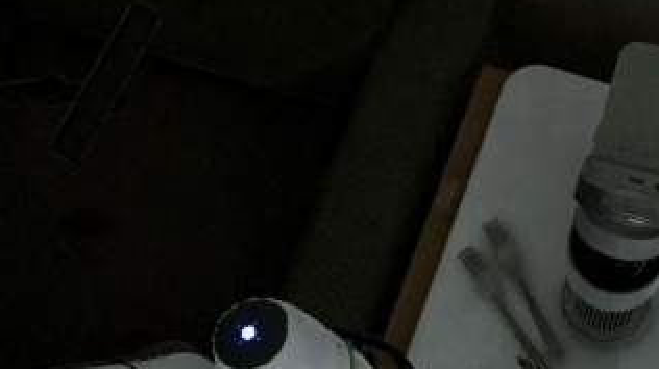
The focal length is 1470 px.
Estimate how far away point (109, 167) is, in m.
2.15
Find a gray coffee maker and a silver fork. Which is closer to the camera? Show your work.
Gray coffee maker: at (618, 190), depth ≈ 150.9 cm
Silver fork: at (511, 261), depth ≈ 182.3 cm
Compare the depths: 150.9 < 182.3
Answer: gray coffee maker
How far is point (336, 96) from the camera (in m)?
2.10
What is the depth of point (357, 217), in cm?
191.5
